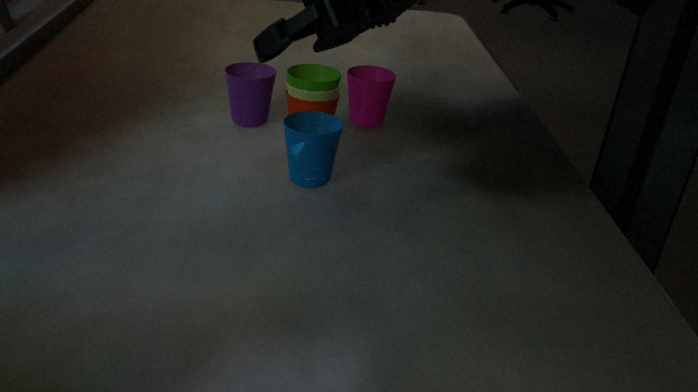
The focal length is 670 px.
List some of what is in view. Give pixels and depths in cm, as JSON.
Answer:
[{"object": "purple plastic cup", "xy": [249, 86], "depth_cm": 100.5}, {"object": "yellow plastic cup", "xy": [298, 94], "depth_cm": 94.2}, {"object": "blue plastic cup", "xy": [308, 137], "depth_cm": 84.5}, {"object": "pink plastic cup", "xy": [363, 102], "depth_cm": 106.1}]

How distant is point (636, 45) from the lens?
43.50 inches

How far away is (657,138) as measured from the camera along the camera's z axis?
1060 millimetres

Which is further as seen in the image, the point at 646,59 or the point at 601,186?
the point at 601,186

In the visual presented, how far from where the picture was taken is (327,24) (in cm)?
77.9

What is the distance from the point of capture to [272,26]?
0.802 metres

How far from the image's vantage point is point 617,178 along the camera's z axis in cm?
114.5

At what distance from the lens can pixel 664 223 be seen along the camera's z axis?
3.728ft

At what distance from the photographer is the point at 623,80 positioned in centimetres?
114.8

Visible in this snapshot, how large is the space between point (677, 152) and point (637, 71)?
14.8 cm

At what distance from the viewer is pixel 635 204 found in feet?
3.666

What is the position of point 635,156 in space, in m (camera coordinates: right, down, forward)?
(0.469, -0.065, 1.096)

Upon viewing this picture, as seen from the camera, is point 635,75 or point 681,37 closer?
point 681,37

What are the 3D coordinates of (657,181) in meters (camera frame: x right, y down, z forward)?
(0.504, -0.024, 1.094)

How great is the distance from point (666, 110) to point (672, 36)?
11.3cm

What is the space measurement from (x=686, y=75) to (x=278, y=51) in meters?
0.621

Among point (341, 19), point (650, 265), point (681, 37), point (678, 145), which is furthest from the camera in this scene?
point (650, 265)

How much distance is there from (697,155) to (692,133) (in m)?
0.046
